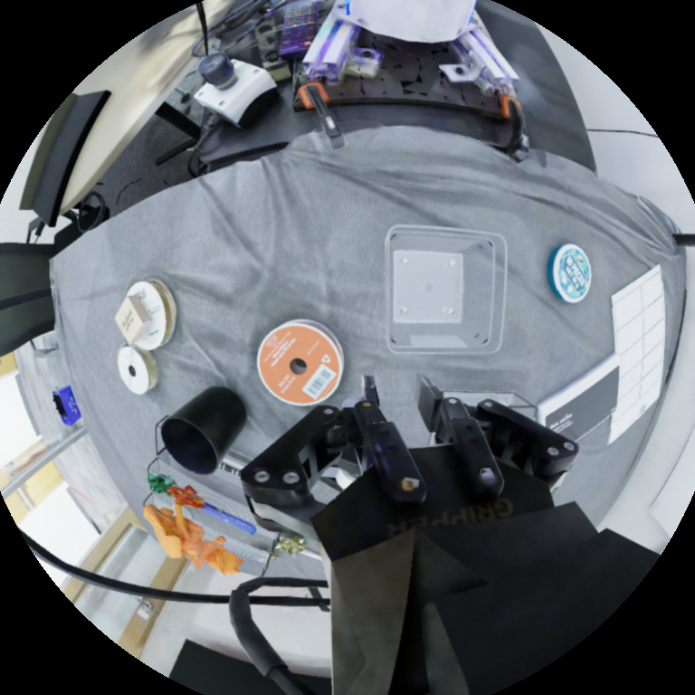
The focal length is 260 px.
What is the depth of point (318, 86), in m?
0.195
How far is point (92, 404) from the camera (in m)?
0.382
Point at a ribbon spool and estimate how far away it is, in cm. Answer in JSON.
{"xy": [163, 299], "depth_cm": 28.6}
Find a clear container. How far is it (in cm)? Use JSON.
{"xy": [442, 311], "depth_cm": 25.9}
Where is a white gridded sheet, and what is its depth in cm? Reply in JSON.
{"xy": [636, 314], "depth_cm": 24.9}
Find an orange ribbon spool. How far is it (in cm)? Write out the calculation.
Location: (280, 368)
Endpoints: (300, 319), (300, 405)
Apparent size = 405 - 319 = 86 px
Actual size ~ 10.1 cm
Depth = focal length * actual size / apparent size = 260 * 10.1 / 86 = 30.5 cm
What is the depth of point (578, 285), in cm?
24.0
